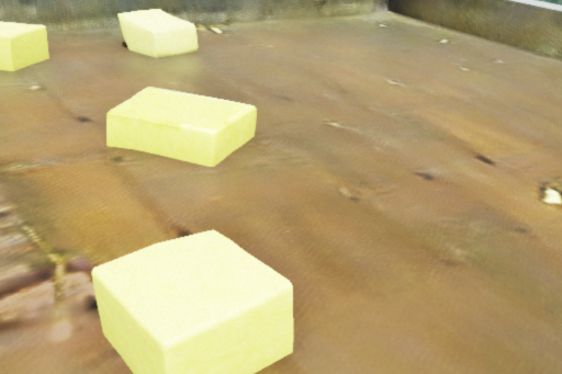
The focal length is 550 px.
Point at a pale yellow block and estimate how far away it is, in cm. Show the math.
Location: (193, 301)
Endpoints: (118, 353), (267, 266)
Size in pixels = √((267 − 118)² + (353 − 266)²) = 173 px
True size ≈ 4.0 cm
Distance from the camera = focal length × true size / size in pixels = 550 × 4.0 / 173 = 12.7 cm
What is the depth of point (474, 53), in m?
0.44
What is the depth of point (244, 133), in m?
0.24
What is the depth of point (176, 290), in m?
0.12
